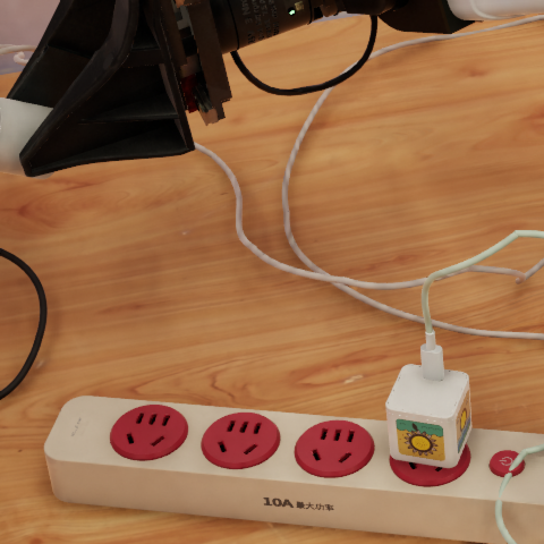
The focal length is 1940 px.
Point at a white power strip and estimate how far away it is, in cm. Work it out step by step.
Position in the image: (283, 482)
Opposite edges: (317, 526), (326, 415)
Span in the image = sqrt((326 - 317)**2 + (526 - 415)**2) = 111 px
Physical span ~ 5.3 cm
Depth = focal length * physical span / span in the image = 1940 * 5.3 / 111 = 92.6 cm
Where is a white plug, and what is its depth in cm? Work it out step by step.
Position in the image: (442, 423)
Opposite edges: (428, 333), (428, 465)
Span in the image = 465 - 333 = 132 px
Physical span ~ 6.3 cm
Depth = focal length * physical span / span in the image = 1940 * 6.3 / 132 = 92.6 cm
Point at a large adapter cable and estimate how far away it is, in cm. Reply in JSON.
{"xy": [10, 388], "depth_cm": 98.8}
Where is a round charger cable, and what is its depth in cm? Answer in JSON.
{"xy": [260, 254], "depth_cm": 101.2}
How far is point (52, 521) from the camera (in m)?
0.917
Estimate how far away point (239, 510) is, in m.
0.902
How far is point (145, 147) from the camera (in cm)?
91.3
